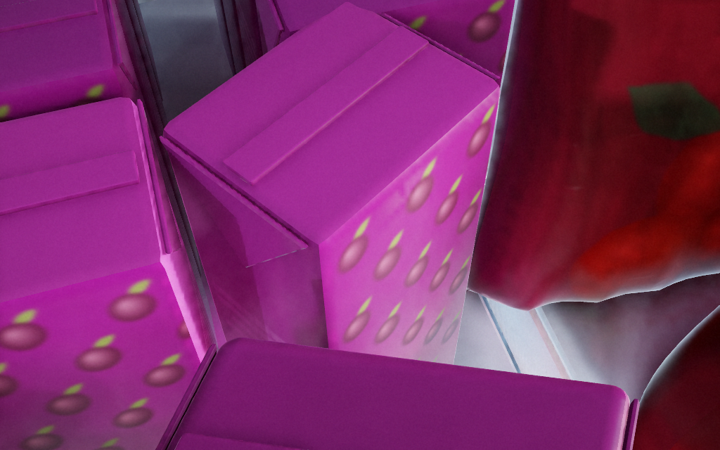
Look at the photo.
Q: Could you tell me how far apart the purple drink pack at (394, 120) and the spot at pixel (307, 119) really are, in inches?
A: 0.6 in
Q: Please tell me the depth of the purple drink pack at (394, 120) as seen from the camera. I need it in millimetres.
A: 132 mm
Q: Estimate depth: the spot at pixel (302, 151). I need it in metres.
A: 0.128 m
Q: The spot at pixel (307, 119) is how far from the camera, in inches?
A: 5.1 in
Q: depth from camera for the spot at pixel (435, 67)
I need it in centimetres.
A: 13.9 cm
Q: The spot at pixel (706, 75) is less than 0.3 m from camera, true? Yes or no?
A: yes
